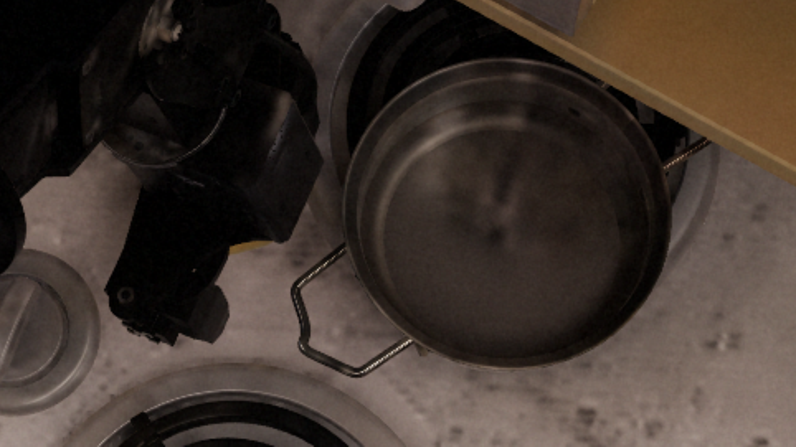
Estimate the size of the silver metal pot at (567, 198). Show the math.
True size ≈ 9.6 cm
Edges: (347, 170), (642, 305)
Size in the image = √((642 − 347)² + (305 − 170)²) = 324 px
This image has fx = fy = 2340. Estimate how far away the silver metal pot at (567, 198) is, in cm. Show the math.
Distance from the camera = focal length × true size ÷ size in the image = 2340 × 9.6 ÷ 324 = 69.3 cm
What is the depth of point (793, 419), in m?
0.72
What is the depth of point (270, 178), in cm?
62.6
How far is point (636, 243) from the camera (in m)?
0.72
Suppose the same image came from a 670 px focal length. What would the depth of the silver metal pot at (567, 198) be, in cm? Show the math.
Distance from the camera = focal length × true size ÷ size in the image = 670 × 9.6 ÷ 324 = 19.9 cm
